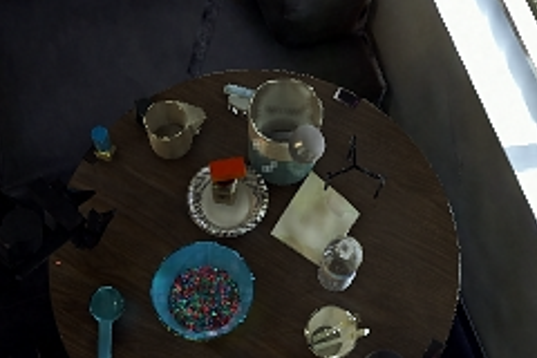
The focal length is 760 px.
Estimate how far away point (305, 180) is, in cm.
145.5
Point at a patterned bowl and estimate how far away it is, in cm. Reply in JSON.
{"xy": [240, 215], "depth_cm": 144.4}
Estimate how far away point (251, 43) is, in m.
2.309
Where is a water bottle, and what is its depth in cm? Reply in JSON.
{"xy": [341, 278], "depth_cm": 130.3}
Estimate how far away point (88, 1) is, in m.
2.325
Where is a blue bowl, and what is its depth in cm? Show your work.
Position in the image: (177, 267)
Edges: (166, 326), (238, 255)
Size in pixels = sqrt((238 - 166)^2 + (326 - 255)^2) = 101 px
Actual size: about 17.4 cm
Depth = focal length * actual size / size in pixels = 760 * 17.4 / 101 = 130.9 cm
